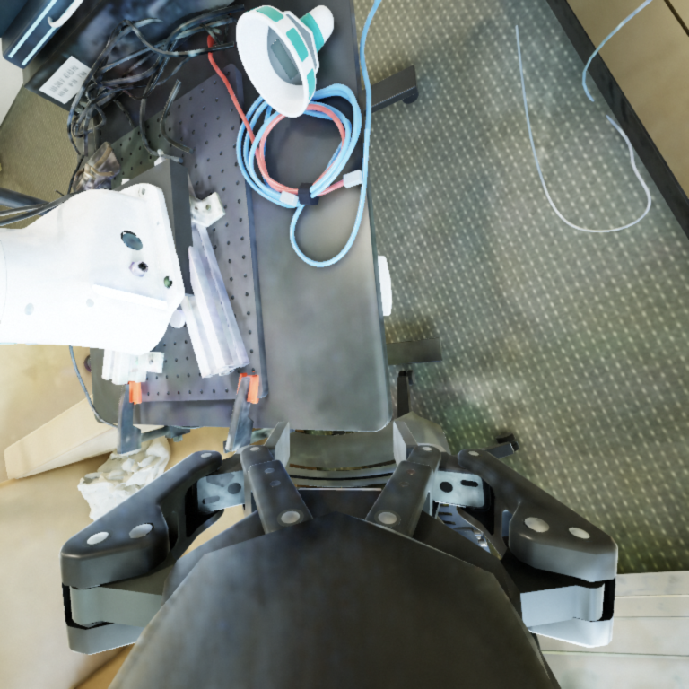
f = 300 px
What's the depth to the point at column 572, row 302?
81.4 cm.
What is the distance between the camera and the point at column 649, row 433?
75.0 cm.
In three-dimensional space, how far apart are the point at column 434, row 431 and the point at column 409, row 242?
66.4 cm.
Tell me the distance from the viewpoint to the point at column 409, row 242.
100.5 cm.
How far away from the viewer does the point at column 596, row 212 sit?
79.0 cm.
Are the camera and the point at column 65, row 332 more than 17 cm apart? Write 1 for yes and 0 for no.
1
